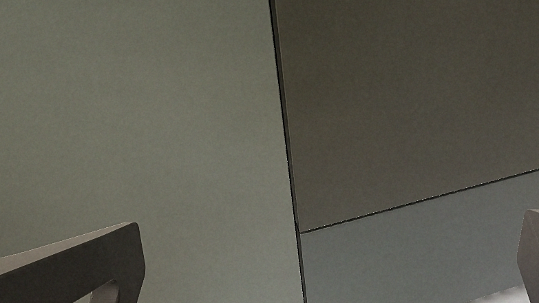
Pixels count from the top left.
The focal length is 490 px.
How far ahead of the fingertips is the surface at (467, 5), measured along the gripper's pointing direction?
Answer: Around 11.1 inches
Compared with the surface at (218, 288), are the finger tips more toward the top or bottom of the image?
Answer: Top
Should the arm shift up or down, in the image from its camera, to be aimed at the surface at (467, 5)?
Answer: Up
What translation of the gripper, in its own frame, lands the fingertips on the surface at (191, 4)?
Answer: 3.3 inches left / 1.2 inches up / 8.5 inches forward
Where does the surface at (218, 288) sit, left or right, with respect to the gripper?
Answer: Left
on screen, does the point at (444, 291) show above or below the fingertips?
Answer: Below
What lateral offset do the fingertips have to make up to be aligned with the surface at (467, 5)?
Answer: 4.2 inches right
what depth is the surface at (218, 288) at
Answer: Around 20.0 inches
